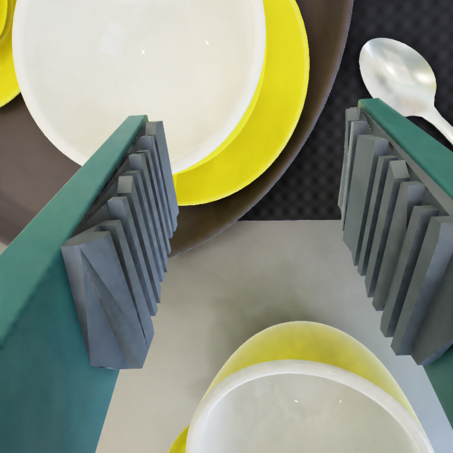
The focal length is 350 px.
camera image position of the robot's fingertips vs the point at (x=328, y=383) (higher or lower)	higher
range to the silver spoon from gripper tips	129 millimetres
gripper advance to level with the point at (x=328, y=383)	35 millimetres
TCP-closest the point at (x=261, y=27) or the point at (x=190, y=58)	the point at (x=261, y=27)
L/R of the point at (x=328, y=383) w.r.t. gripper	right
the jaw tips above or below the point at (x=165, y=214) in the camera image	above
